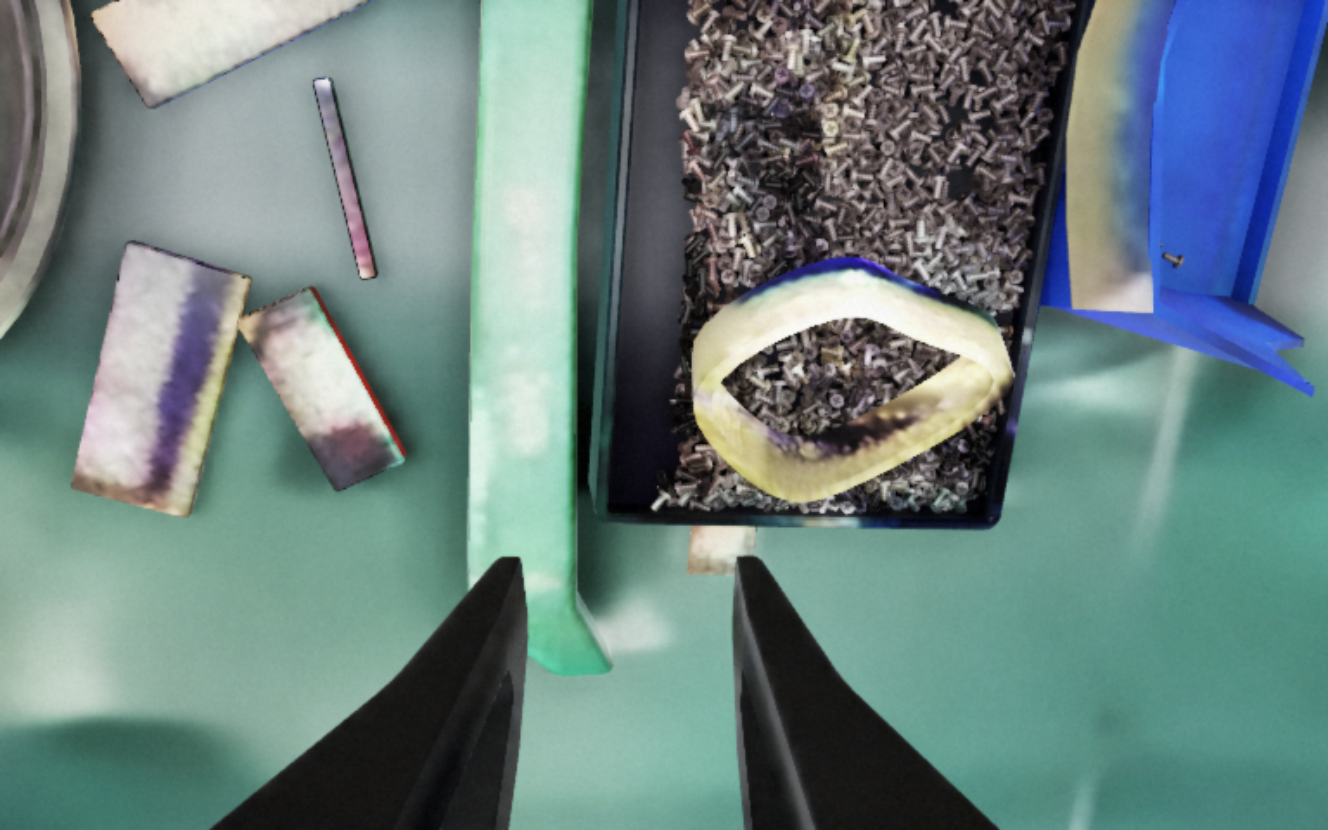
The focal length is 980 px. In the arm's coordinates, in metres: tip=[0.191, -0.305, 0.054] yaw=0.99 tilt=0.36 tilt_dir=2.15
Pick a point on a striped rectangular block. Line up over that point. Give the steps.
Striped rectangular block: pixel (159, 296)
Going straight down, the gripper lands at: (575, 377)
Error right in the image ~ -0.095 m
Error up in the image ~ 0.024 m
Image right, in the arm's axes = (cos(yaw), sin(yaw)) = (cos(0.99), sin(0.99)) = (0.549, 0.836)
Image up, in the arm's axes = (-sin(yaw), cos(yaw)) = (-0.836, 0.549)
Move = error right * image right + error up * image up = -0.095 * (0.549, 0.836) + 0.024 * (-0.836, 0.549) = (-0.072, -0.066) m
Goal = tip + move = (0.191, -0.305) + (-0.072, -0.066) = (0.119, -0.371) m
Length of the move = sqrt((-0.072)**2 + (-0.066)**2) = 0.098 m
Lined up before moving (within 0.02 m)? 0.098 >= 0.02, so no
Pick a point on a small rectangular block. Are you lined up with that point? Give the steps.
Small rectangular block: pixel (284, 329)
Going straight down, the gripper lands at: (575, 377)
Error right in the image ~ -0.067 m
Error up in the image ~ 0.016 m
Image right, in the arm's axes = (cos(yaw), sin(yaw)) = (cos(0.99), sin(0.99)) = (0.549, 0.836)
Image up, in the arm's axes = (-sin(yaw), cos(yaw)) = (-0.836, 0.549)
Move = error right * image right + error up * image up = -0.067 * (0.549, 0.836) + 0.016 * (-0.836, 0.549) = (-0.050, -0.047) m
Goal = tip + move = (0.191, -0.305) + (-0.050, -0.047) = (0.141, -0.352) m
Length of the move = sqrt((-0.050)**2 + (-0.047)**2) = 0.069 m
Lined up (within 0.02 m)? 0.069 >= 0.02, so no
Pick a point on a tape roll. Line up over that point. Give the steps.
Tape roll: pixel (803, 478)
Going straight down, the gripper lands at: (575, 377)
Error right in the image ~ 0.050 m
Error up in the image ~ -0.018 m
Image right, in the arm's axes = (cos(yaw), sin(yaw)) = (cos(0.99), sin(0.99)) = (0.549, 0.836)
Image up, in the arm's axes = (-sin(yaw), cos(yaw)) = (-0.836, 0.549)
Move = error right * image right + error up * image up = 0.050 * (0.549, 0.836) + (-0.018) * (-0.836, 0.549) = (0.042, 0.032) m
Goal = tip + move = (0.191, -0.305) + (0.042, 0.032) = (0.233, -0.273) m
Length of the move = sqrt(0.042**2 + 0.032**2) = 0.053 m
Lined up before moving (within 0.02 m)? 0.053 >= 0.02, so no
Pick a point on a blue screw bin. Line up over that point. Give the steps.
Blue screw bin: pixel (1178, 153)
Going straight down, the gripper lands at: (575, 377)
Error right in the image ~ 0.156 m
Error up in the image ~ 0.054 m
Image right, in the arm's axes = (cos(yaw), sin(yaw)) = (cos(0.99), sin(0.99)) = (0.549, 0.836)
Image up, in the arm's axes = (-sin(yaw), cos(yaw)) = (-0.836, 0.549)
Move = error right * image right + error up * image up = 0.156 * (0.549, 0.836) + 0.054 * (-0.836, 0.549) = (0.041, 0.160) m
Goal = tip + move = (0.191, -0.305) + (0.041, 0.160) = (0.232, -0.145) m
Length of the move = sqrt(0.041**2 + 0.160**2) = 0.165 m
Lined up before moving (within 0.02 m)? 0.165 >= 0.02, so no
